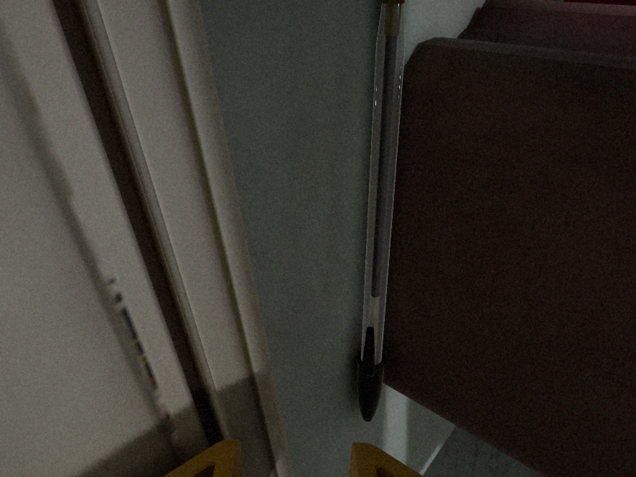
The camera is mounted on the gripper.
How far is pixel [498, 131] from me, looking through this camera? In inches, please. A rough figure will do. 5
Estimate how far from the lens pixel [473, 135] is. In inches, please. A rough figure will do. 5
Could you figure out which of pixel [484, 308] and pixel [406, 315] is farther away? pixel [406, 315]
Pixel [418, 267] is how far from the camera? In inches, please. A rough figure will do. 7
How far into the scene is pixel [410, 267], counting from the camera? In inches, please. A rough figure will do. 7
What's the camera's distance to pixel [516, 374]? In inches, please. A rough figure will do. 6
